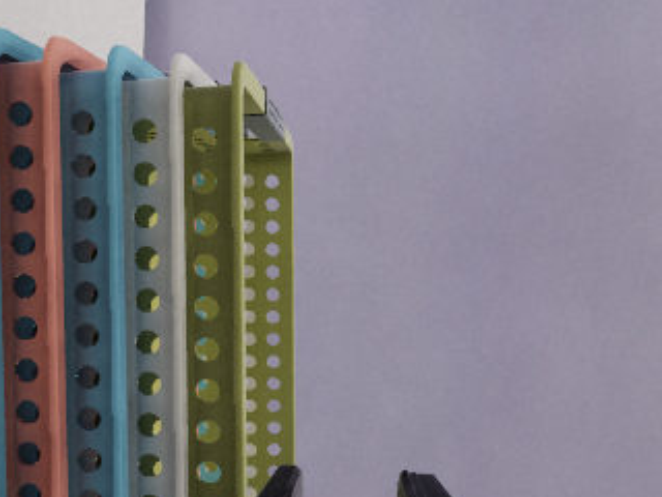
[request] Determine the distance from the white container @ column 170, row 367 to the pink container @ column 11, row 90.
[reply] 0.111 m
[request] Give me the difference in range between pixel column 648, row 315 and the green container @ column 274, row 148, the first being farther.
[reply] 0.216 m
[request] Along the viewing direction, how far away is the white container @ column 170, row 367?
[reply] 0.232 m
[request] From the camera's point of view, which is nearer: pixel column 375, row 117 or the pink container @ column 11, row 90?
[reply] The pink container @ column 11, row 90
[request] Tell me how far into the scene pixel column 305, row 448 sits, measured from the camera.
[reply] 0.627 m
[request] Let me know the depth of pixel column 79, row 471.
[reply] 0.233 m
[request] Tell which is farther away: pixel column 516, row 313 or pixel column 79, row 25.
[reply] Pixel column 516, row 313
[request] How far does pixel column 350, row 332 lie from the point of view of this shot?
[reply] 0.633 m
